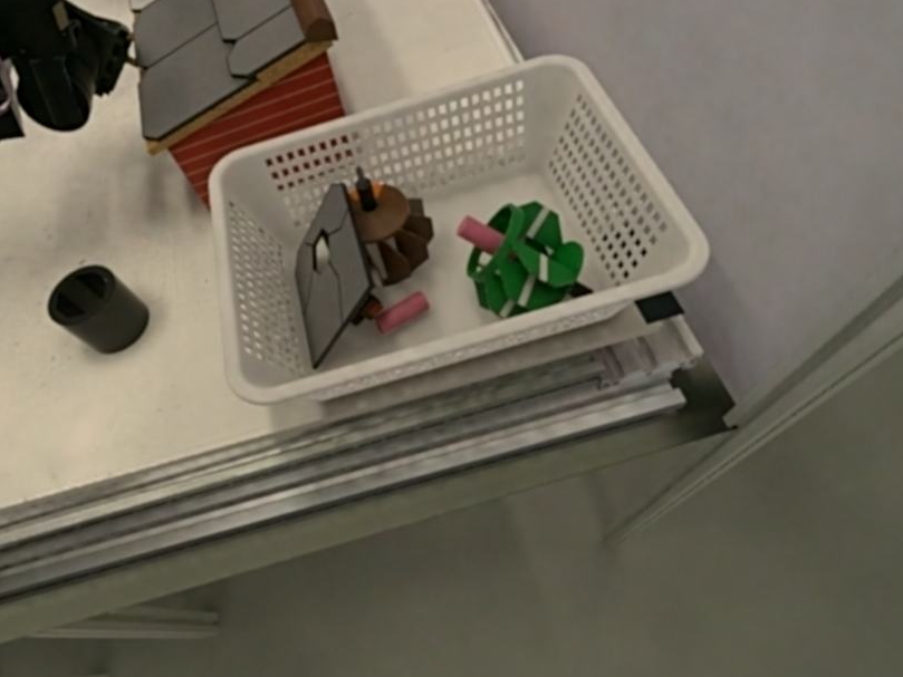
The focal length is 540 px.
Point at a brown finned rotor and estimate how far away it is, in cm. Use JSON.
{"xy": [388, 205], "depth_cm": 47.2}
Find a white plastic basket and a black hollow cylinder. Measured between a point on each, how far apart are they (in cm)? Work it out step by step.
White plastic basket: at (678, 255), depth ≈ 38.3 cm
Black hollow cylinder: at (108, 319), depth ≈ 51.0 cm
Gap across the image ≈ 47.4 cm
Depth gap = 51.0 - 38.3 = 12.7 cm
Straight-line distance = √(gap across the image² + depth gap²) = √(47.4² + 12.7²) = 49.1 cm
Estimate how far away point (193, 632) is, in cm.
103.5
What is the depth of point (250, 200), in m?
0.518
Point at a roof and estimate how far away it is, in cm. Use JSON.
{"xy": [220, 70], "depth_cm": 52.0}
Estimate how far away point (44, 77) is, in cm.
45.3
